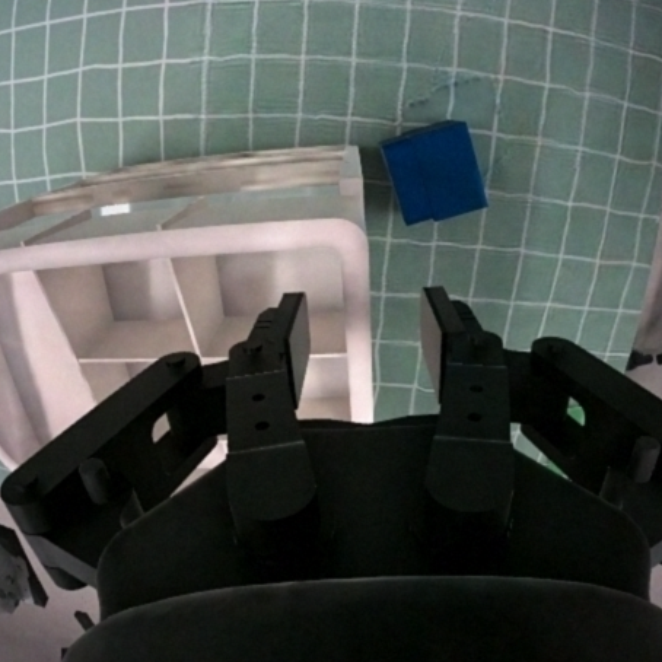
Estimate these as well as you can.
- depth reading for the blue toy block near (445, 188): 31.1 cm
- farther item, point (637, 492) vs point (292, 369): point (292, 369)
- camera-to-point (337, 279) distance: 20.7 cm
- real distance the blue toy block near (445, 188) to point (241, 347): 24.0 cm
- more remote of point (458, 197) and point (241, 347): point (458, 197)
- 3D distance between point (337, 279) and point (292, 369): 8.8 cm
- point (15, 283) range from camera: 21.5 cm
